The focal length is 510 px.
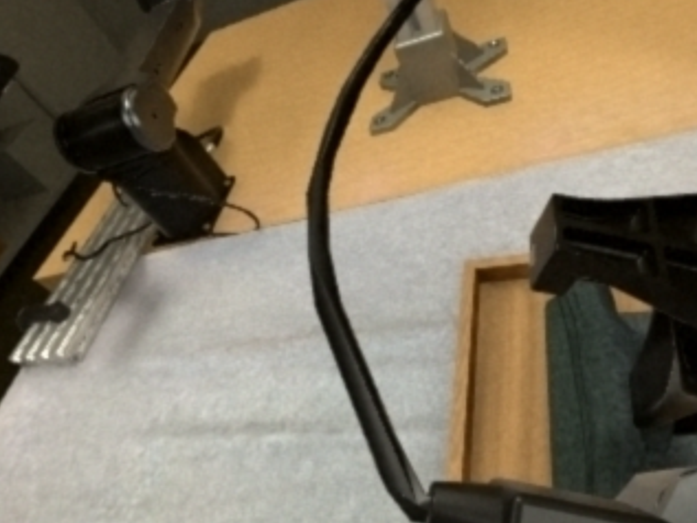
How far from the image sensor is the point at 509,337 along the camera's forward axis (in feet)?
1.038

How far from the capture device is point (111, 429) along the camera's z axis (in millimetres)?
435

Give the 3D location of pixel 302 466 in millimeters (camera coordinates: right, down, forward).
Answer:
(-24, 129, 338)

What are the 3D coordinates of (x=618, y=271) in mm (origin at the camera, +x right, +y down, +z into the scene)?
(66, 2, 117)

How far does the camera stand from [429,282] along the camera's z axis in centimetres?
38.5

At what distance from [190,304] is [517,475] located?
1.094 feet

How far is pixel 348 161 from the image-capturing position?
0.544 meters

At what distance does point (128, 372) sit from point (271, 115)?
376 mm

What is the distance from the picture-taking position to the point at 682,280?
122mm

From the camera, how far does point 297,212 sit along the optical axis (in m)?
0.525

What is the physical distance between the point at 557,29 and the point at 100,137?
48.0 cm

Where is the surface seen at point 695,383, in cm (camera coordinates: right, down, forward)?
(9.2, 3.1, 12.7)

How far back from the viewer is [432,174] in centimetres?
47.2

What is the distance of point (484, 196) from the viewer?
41.6 centimetres

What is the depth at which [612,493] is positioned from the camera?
0.588 ft
